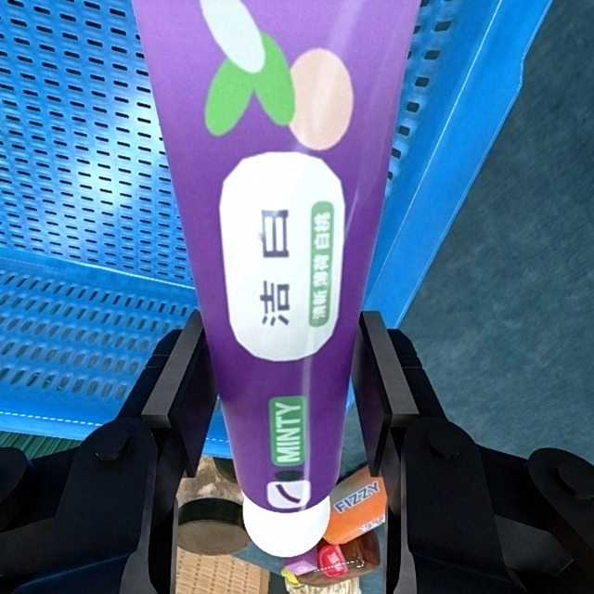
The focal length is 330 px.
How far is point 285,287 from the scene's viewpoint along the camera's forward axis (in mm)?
65

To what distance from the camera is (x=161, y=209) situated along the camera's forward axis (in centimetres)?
21.8

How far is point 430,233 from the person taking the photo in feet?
0.385

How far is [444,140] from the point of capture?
10.2 centimetres

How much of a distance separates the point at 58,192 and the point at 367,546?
20.03 inches

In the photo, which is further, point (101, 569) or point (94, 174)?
point (94, 174)

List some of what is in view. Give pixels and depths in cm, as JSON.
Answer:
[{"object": "blue basket", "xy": [77, 415], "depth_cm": 17.3}, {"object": "purple toothpaste tube", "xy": [262, 175], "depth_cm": 5.8}]

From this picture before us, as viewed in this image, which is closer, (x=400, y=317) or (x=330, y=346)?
(x=330, y=346)

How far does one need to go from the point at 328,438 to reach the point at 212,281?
5.4 centimetres

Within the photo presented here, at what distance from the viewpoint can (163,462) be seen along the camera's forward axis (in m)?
0.061

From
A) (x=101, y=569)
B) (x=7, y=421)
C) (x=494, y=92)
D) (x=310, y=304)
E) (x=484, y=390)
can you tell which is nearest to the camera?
(x=101, y=569)

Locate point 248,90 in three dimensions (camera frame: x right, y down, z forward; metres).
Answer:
(-0.008, -0.034, 0.055)

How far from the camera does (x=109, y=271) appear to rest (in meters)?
0.241

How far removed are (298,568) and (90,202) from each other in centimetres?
46.2

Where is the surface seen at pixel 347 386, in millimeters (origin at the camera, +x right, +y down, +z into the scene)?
(14, 25, 91)

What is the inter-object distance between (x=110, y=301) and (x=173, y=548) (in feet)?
0.673

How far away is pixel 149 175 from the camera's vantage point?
0.690 feet

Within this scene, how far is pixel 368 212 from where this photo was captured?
0.066 meters
